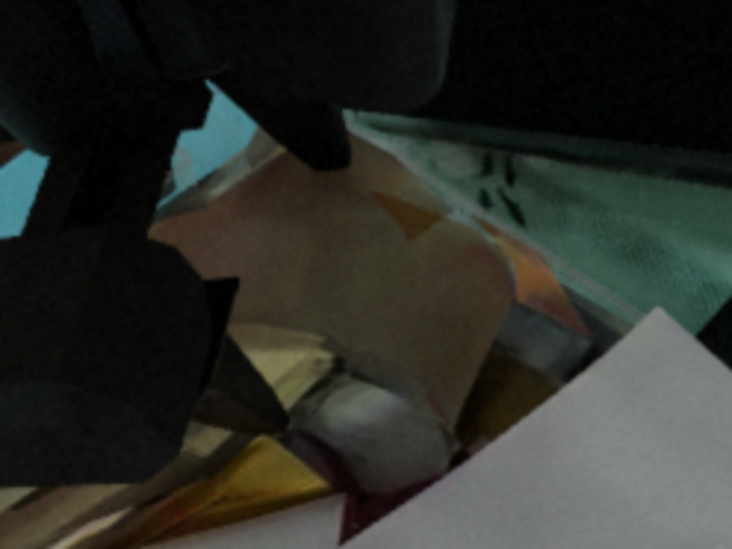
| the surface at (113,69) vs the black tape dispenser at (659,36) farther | The black tape dispenser at (659,36) |
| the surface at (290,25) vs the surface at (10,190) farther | The surface at (10,190) |
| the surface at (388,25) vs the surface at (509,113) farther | The surface at (509,113) |
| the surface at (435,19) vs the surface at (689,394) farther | The surface at (689,394) |
